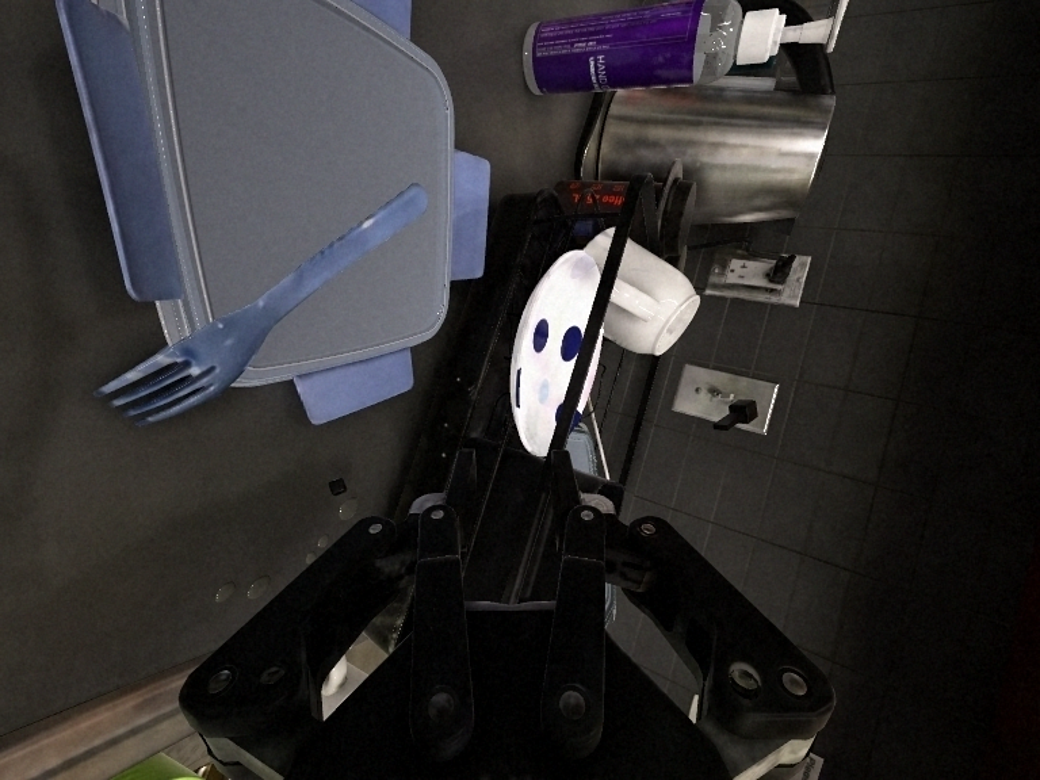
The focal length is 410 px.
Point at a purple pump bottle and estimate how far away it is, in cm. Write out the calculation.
Pixel: (631, 53)
Edges: (523, 53), (837, 33)
Apparent size = sqrt((837 - 523)**2 + (53 - 33)**2) = 315 px
Physical size ~ 20.9 cm
Distance = focal length * physical size / apparent size = 410 * 20.9 / 315 = 27.2 cm
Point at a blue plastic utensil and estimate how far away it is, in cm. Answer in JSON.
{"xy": [209, 352], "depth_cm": 15.7}
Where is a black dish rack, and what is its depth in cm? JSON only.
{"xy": [539, 497], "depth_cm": 24.6}
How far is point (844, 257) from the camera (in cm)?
49.2
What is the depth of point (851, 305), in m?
0.482
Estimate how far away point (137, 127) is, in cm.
12.6
